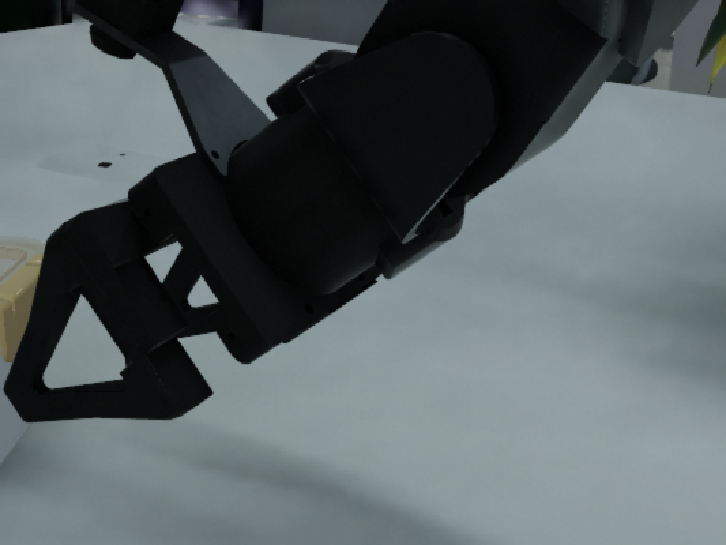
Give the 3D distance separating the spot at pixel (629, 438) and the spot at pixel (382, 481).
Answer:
roughly 119 millimetres
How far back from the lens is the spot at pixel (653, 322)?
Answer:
roughly 740 millimetres
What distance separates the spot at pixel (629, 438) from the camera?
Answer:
roughly 599 millimetres
